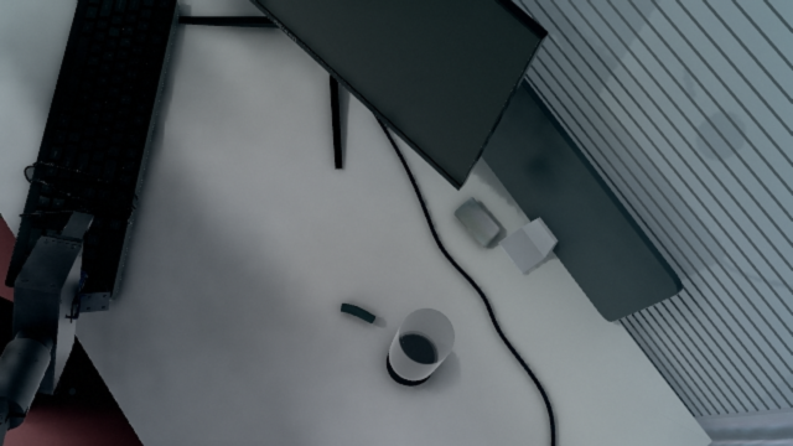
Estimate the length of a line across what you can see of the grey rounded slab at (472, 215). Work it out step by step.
True size ≈ 6.3 cm
Edge pixels: (462, 204), (492, 238)
Apparent size = √((492 − 462)² + (238 − 204)²) = 45 px
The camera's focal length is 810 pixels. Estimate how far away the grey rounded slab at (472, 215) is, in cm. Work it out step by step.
Depth = focal length × true size ÷ apparent size = 810 × 6.3 ÷ 45 = 113.4 cm
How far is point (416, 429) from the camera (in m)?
1.040
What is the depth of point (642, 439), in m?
1.061
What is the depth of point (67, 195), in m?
1.059
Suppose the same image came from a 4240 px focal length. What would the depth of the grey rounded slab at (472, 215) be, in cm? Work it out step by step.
Depth = focal length × true size ÷ apparent size = 4240 × 6.3 ÷ 45 = 593.6 cm
